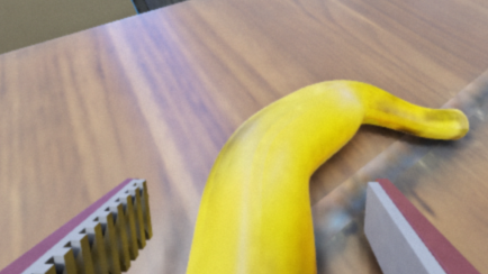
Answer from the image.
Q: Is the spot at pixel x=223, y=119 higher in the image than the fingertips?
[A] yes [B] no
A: [A]
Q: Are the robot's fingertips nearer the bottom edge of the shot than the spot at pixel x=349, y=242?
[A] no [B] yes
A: [A]
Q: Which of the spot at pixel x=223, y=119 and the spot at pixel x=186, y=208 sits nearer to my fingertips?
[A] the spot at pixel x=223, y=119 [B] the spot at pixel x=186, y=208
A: [B]
